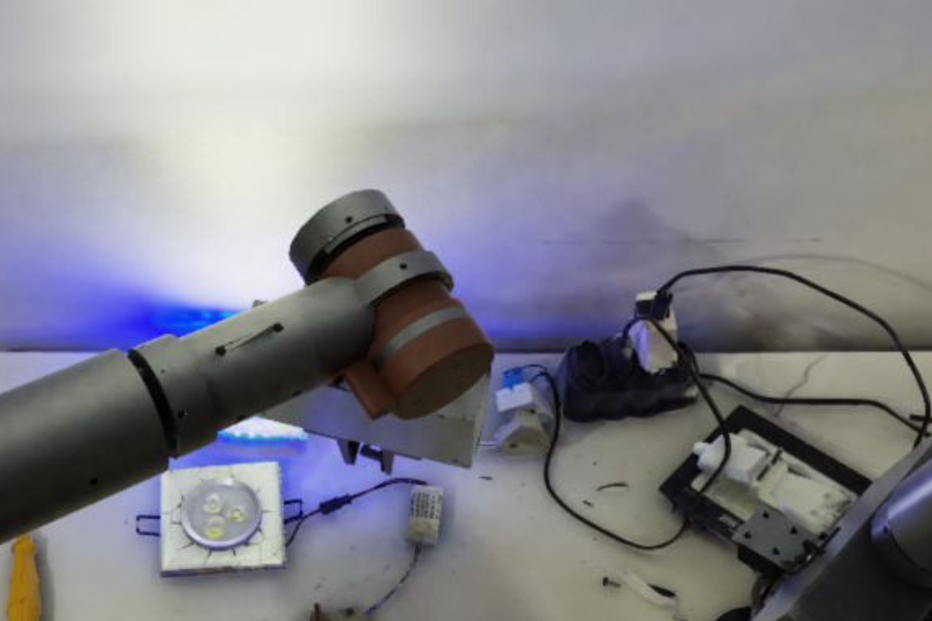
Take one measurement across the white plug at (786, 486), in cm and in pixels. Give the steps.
Physical size ≈ 5.7 cm
Edge pixels: (760, 467), (834, 521)
Size in pixels = sqrt((834 - 760)^2 + (521 - 467)^2) = 92 px
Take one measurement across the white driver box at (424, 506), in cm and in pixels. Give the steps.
Physical size ≈ 3.9 cm
Edge pixels: (420, 541), (427, 486)
Size in pixels = sqrt((427 - 420)^2 + (541 - 486)^2) = 55 px
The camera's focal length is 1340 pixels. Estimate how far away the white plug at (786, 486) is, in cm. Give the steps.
Depth = focal length * physical size / size in pixels = 1340 * 5.7 / 92 = 83.0 cm
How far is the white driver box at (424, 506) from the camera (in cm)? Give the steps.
Depth = focal length * physical size / size in pixels = 1340 * 3.9 / 55 = 95.0 cm
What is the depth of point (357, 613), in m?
0.878
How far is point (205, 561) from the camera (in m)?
0.893
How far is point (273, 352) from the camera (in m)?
0.581
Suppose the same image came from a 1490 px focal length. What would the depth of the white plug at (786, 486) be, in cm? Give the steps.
Depth = focal length * physical size / size in pixels = 1490 * 5.7 / 92 = 92.3 cm
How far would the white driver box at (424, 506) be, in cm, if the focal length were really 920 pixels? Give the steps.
Depth = focal length * physical size / size in pixels = 920 * 3.9 / 55 = 65.2 cm
